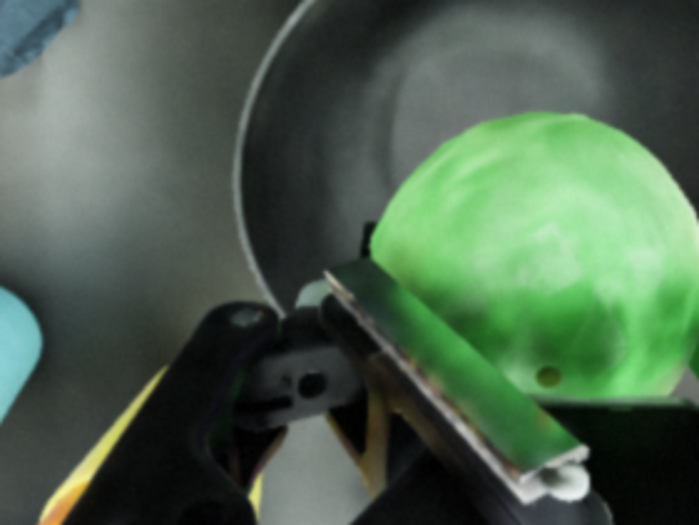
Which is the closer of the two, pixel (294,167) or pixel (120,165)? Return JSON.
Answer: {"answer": "pixel (294,167)"}
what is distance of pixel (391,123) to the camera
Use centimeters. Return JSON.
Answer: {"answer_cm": 24.9}
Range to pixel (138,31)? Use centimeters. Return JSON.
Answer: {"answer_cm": 24.7}
